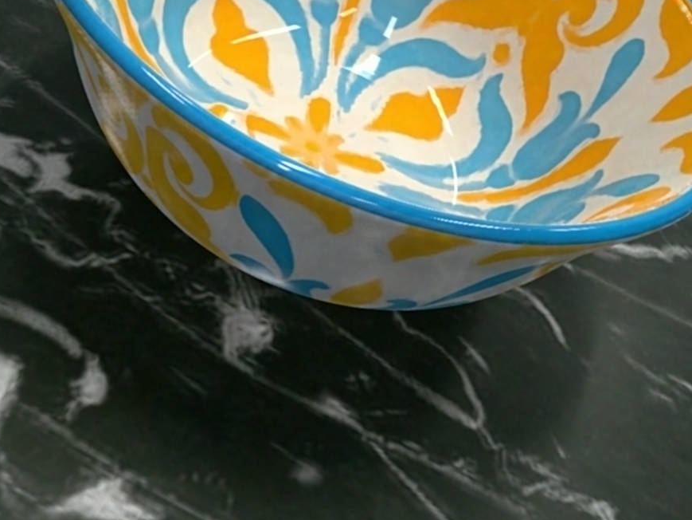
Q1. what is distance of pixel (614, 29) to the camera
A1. The range from the camera to pixel (614, 29) is 206 millimeters.

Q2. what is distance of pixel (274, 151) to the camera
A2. The range from the camera to pixel (274, 151) is 130 millimeters.

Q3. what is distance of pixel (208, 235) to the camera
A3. The range from the camera to pixel (208, 235) is 160 millimeters.

